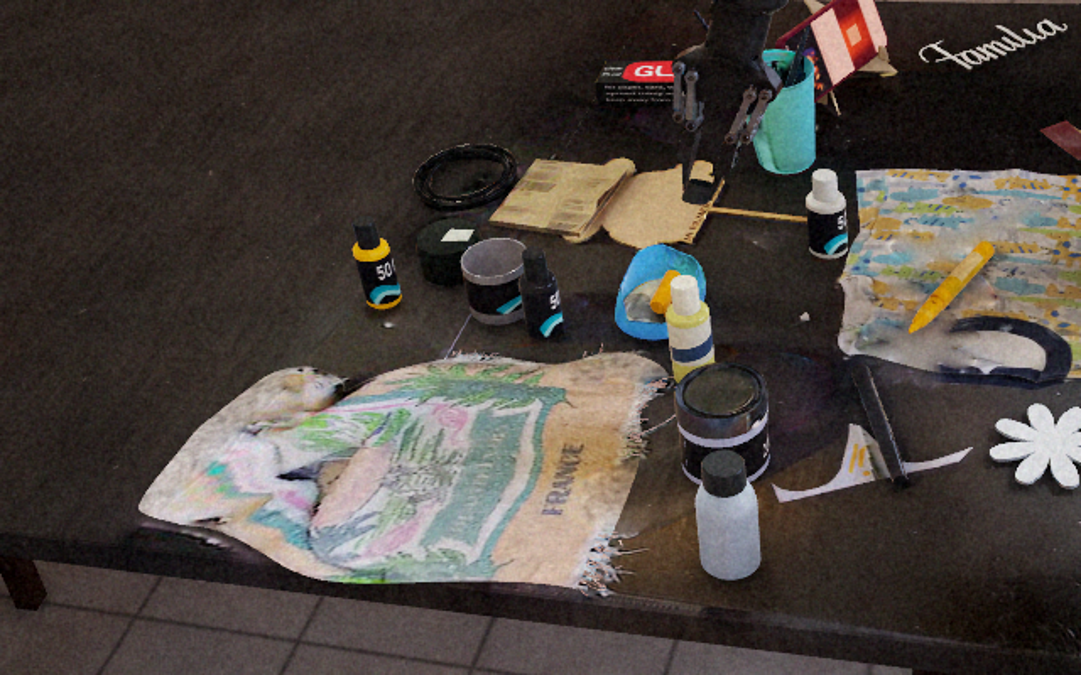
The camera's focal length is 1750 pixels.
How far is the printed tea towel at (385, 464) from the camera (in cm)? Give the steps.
True size ≈ 39.7 cm
Edges: (174, 458), (636, 472)
Apparent size = √((636 − 174)² + (472 − 458)²) = 462 px
Distance = focal length × true size ÷ apparent size = 1750 × 39.7 ÷ 462 = 150.4 cm
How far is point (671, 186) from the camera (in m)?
1.75
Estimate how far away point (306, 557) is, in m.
1.39
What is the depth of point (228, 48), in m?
2.12
